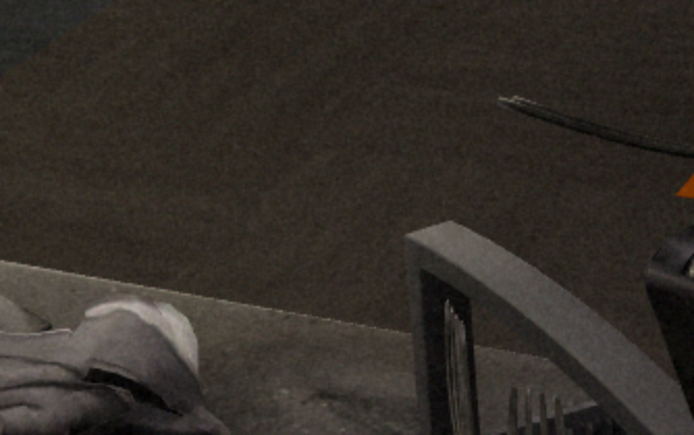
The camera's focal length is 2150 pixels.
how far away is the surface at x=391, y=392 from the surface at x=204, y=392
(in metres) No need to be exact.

The Euclidean distance from the surface at x=204, y=392 to the surface at x=391, y=392 measures 0.09 meters.

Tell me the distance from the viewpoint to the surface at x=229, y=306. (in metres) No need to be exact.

The distance between the lens and the surface at x=229, y=306 is 1.07 meters.

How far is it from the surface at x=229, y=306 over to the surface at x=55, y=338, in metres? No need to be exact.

Going straight from the surface at x=229, y=306 to the surface at x=55, y=338 covers 0.14 meters.

